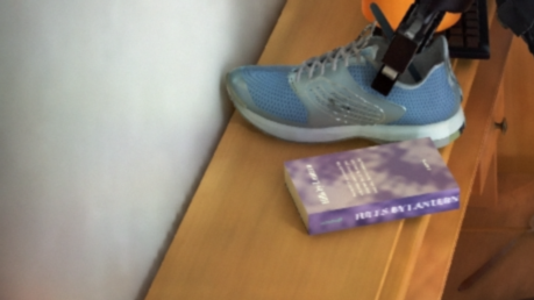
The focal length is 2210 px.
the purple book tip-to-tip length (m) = 0.17
